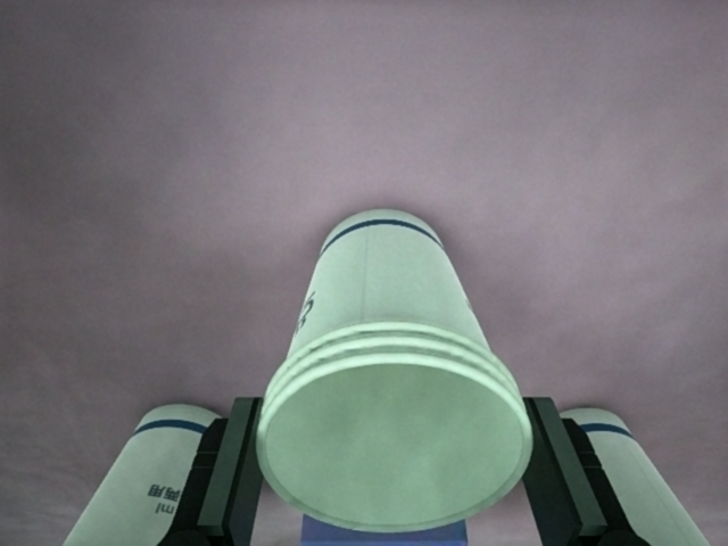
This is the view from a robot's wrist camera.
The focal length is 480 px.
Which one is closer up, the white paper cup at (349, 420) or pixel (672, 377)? I'd say the white paper cup at (349, 420).
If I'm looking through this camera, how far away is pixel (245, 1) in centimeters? Roughly 15.3 cm.
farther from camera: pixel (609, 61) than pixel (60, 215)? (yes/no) No.
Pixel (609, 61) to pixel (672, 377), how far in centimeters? Just about 16.6 cm.
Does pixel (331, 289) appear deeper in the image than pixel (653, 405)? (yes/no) No.
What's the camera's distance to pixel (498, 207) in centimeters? Depth: 19.1 cm.
